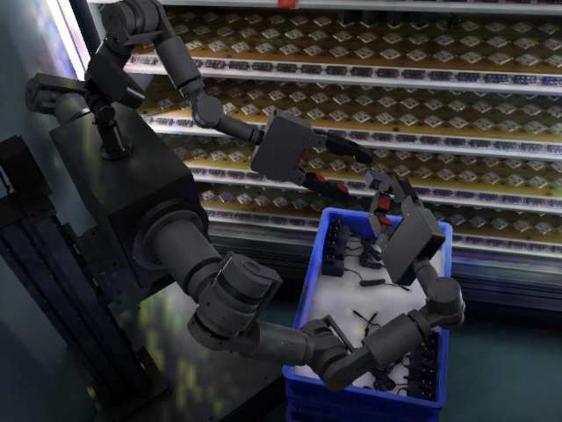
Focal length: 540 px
What's the depth to the adapter at (371, 177) (meters)? Tell me briefly. 1.51 meters from the camera.
Is point (556, 418) in front of point (116, 116), as seen from the camera? No
For this image, is the blue bin at (309, 389) less than 2.3 meters away from the camera? Yes
How far is the adapter at (371, 177) to point (116, 116) (meters)? Tell me briefly. Looks like 0.71 meters.
